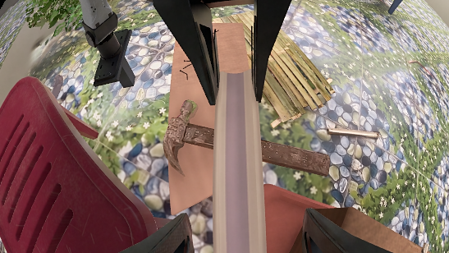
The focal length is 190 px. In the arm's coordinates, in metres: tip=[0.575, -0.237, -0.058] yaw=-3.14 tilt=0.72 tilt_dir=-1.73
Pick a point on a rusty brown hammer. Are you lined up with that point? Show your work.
Rusty brown hammer: at (178, 125)
Where the gripper would land if lowered straight down: (242, 221)
Offset right in the picture ≈ -0.079 m
Offset up in the picture ≈ 0.131 m
Picture right, in the arm's axes = (cos(yaw), sin(yaw)) = (cos(-3.14), sin(-3.14)) = (-1.000, -0.002)
Picture up, in the arm's axes = (-sin(yaw), cos(yaw)) = (0.002, -1.000)
Move = offset right × picture right + offset up × picture up = -0.079 × (-1.000, -0.002) + 0.131 × (0.002, -1.000) = (0.079, -0.131) m
New position = tip + move = (0.575, -0.237) + (0.079, -0.131) = (0.654, -0.368) m
Distance to move = √(0.079² + (-0.131)²) = 0.153 m
Lined up (within 0.02 m)? 0.153 ≥ 0.02, so no
